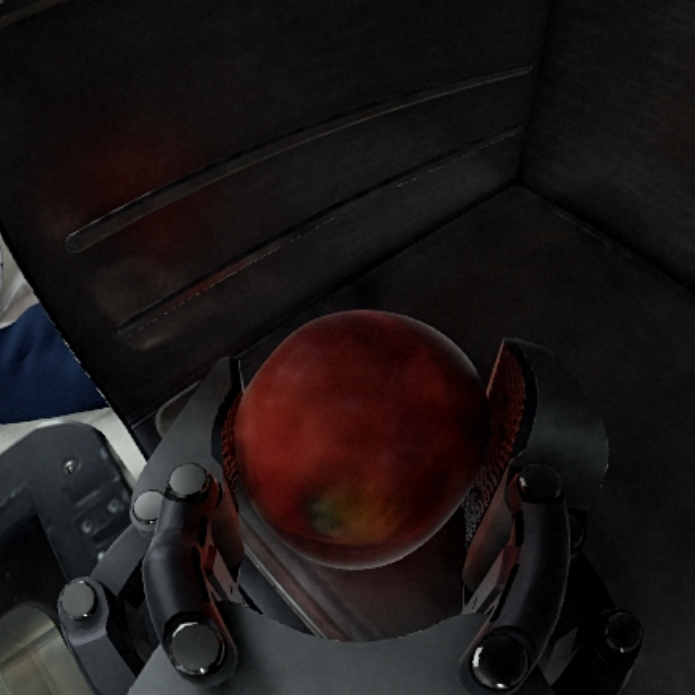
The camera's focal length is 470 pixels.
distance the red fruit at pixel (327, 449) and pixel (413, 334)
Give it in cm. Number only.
3.1

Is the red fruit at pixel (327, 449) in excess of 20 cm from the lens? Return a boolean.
False

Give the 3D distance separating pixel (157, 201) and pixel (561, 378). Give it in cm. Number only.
10.9

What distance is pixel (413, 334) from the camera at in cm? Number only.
9.9

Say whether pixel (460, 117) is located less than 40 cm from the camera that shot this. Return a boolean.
True

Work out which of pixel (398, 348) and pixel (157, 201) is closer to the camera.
pixel (398, 348)

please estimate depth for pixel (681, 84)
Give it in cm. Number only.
15.1

